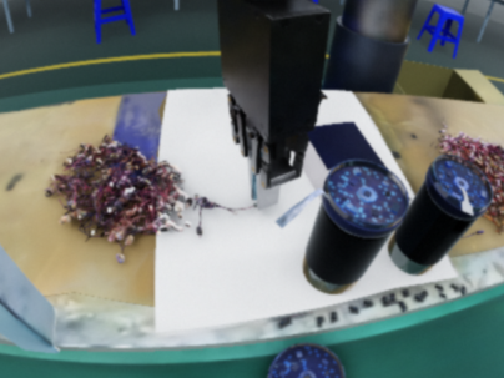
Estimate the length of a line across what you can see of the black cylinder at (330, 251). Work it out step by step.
Physical span: about 5.7 cm
Edge pixels: (308, 241), (367, 268)
Span in pixels = sqrt((367 - 308)^2 + (268 - 241)^2) = 65 px
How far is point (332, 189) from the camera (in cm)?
23.7
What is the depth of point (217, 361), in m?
0.260
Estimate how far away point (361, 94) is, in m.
0.570
